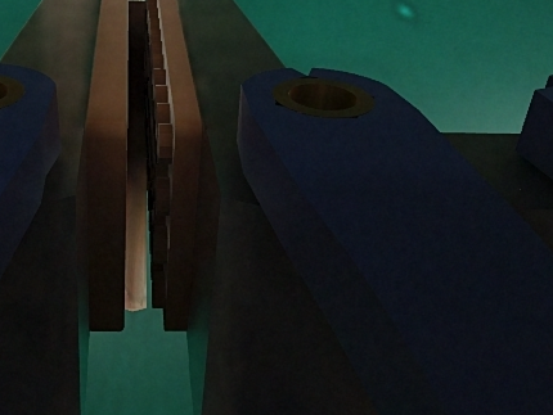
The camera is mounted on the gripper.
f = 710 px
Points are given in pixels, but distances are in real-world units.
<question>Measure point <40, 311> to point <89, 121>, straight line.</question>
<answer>15 millimeters</answer>
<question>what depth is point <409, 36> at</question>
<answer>143 millimeters</answer>
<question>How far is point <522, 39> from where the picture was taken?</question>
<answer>147 millimeters</answer>
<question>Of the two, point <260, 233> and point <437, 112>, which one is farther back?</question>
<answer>point <437, 112></answer>
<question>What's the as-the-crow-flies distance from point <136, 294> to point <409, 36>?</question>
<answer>80 millimeters</answer>
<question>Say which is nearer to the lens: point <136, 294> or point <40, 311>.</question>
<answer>point <40, 311></answer>
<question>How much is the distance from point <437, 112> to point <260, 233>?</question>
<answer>106 millimeters</answer>
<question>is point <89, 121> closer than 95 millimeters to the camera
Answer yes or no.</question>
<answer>yes</answer>
